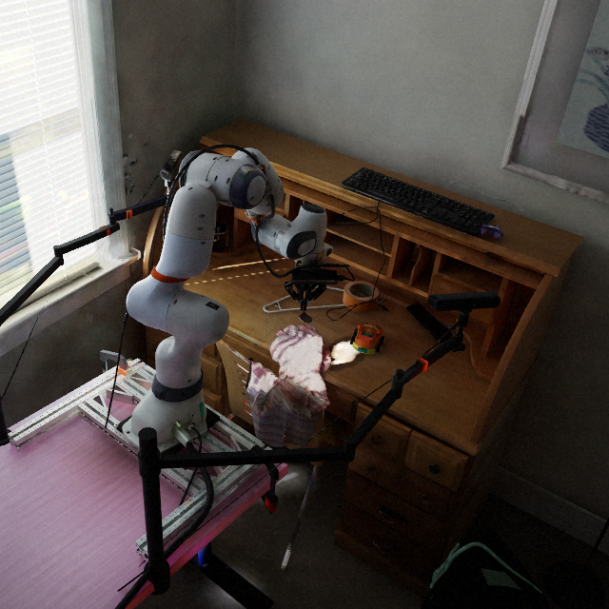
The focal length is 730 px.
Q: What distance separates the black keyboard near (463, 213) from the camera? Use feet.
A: Around 6.9 feet
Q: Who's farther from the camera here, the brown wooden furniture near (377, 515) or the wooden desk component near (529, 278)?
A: The brown wooden furniture
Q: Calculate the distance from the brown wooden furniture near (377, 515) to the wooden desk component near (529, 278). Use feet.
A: Around 3.0 feet
